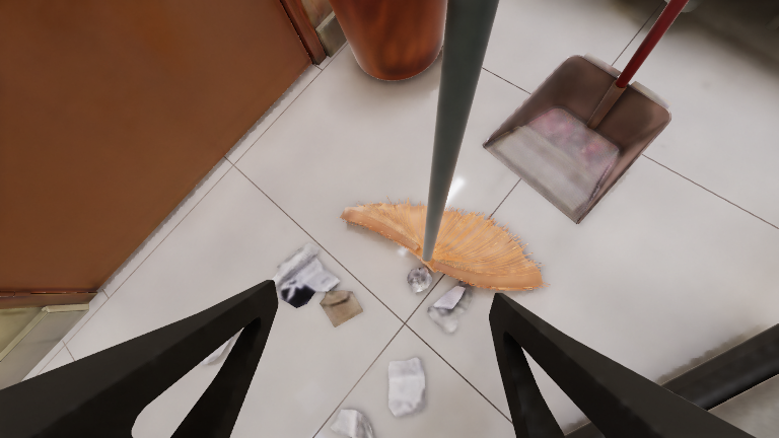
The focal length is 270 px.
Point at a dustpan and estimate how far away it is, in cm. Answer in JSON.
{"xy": [567, 164], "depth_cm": 59.9}
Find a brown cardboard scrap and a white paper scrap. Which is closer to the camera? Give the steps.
Brown cardboard scrap: pixel (338, 311), depth ≈ 60.0 cm
White paper scrap: pixel (399, 397), depth ≈ 54.0 cm
Comparison: 54.0 < 60.0
Closer: white paper scrap
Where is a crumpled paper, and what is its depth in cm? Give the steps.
Location: (439, 309)
Endpoints: (436, 324), (471, 294)
Apparent size = √((471 - 436)² + (324 - 294)²) = 46 px
Physical size ≈ 9.5 cm
Distance = focal length × physical size / apparent size = 270 × 9.5 / 46 = 55.8 cm
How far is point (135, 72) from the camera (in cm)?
49.1
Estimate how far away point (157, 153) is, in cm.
60.3
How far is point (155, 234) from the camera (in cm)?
72.0
